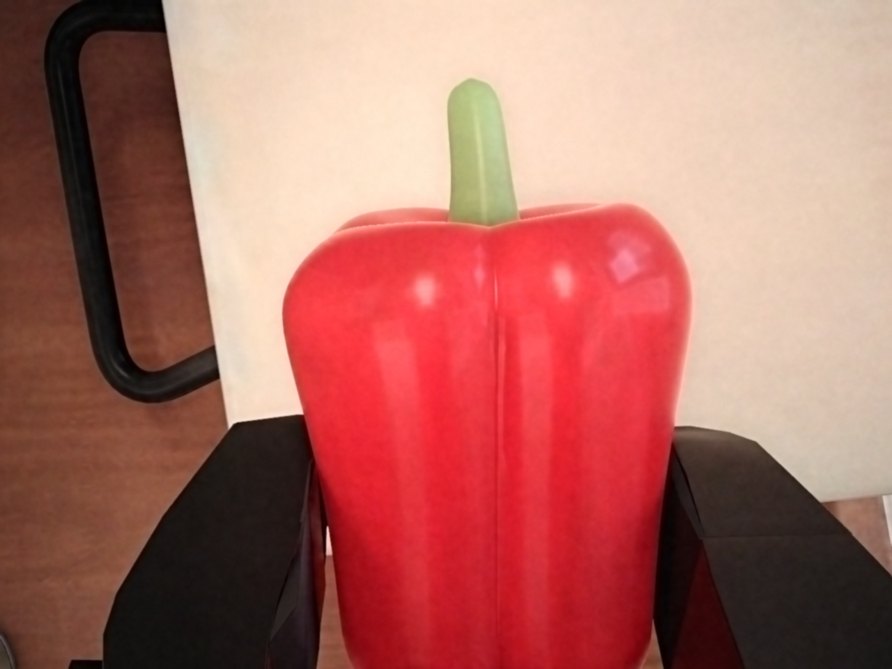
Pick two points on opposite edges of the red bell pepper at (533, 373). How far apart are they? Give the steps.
Physical size ≈ 4.0 cm
Edge pixels: (292, 373), (684, 373)
Size in pixels = 684 - 292 = 392 px
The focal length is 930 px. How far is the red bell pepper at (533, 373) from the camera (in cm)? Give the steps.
Depth = focal length · physical size / size in pixels = 930 · 4.0 / 392 = 9.5 cm
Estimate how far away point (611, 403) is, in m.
0.090
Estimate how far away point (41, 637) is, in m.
0.286
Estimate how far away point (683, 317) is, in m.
0.095
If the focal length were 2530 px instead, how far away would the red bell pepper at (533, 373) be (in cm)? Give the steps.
Depth = focal length · physical size / size in pixels = 2530 · 4.0 / 392 = 25.8 cm
